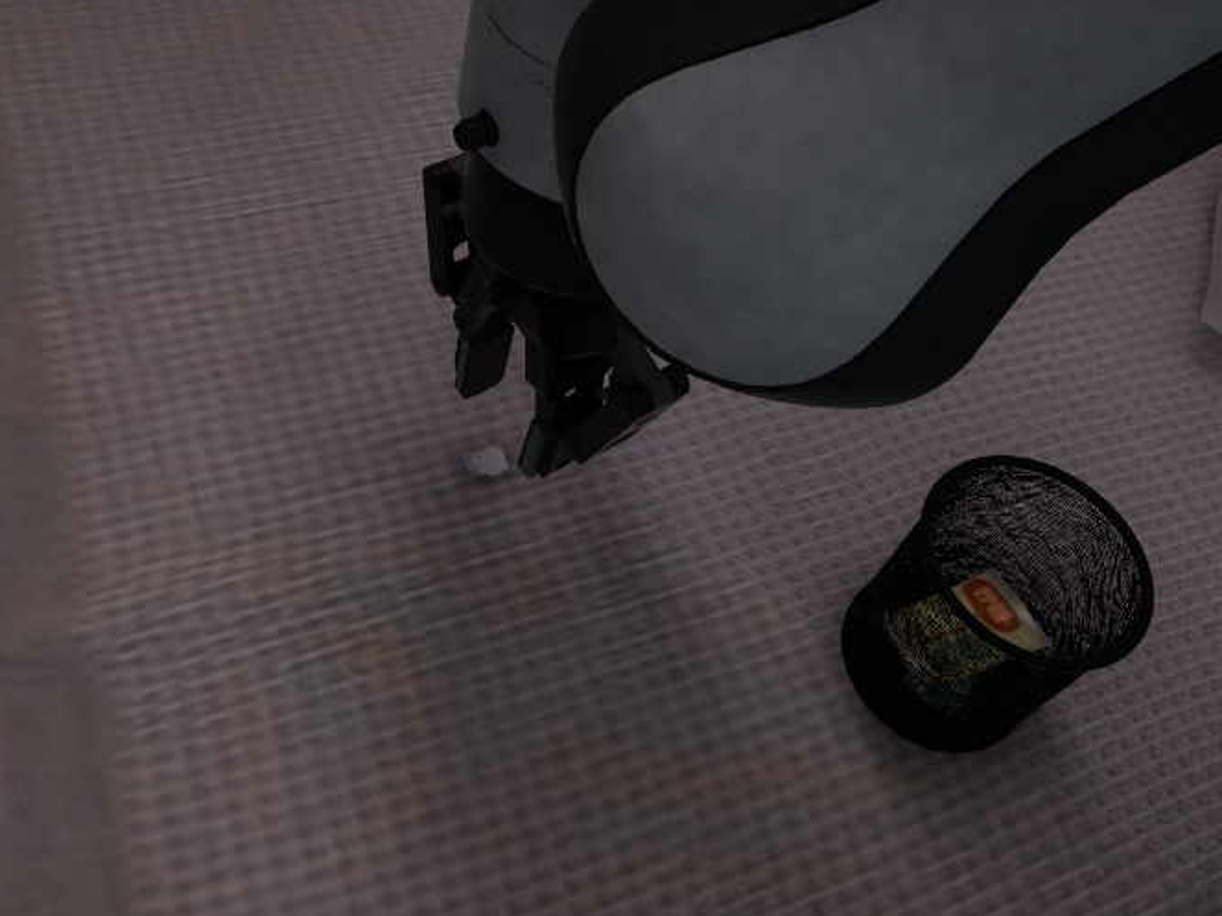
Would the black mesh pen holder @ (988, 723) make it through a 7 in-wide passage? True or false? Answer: True.
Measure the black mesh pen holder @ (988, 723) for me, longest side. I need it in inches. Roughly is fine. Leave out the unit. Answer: 5
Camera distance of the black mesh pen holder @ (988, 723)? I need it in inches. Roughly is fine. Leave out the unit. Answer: 20
